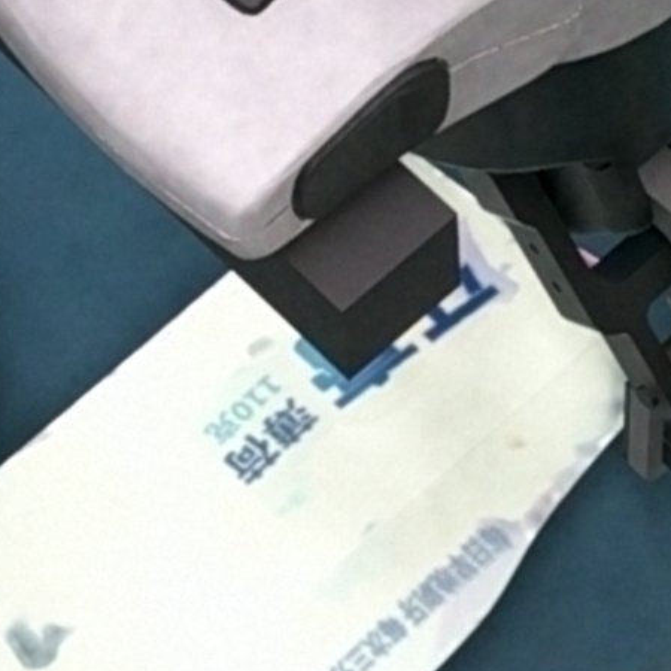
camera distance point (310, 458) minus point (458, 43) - 17.1 cm
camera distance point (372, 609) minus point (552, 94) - 11.2 cm
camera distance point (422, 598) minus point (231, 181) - 16.7 cm
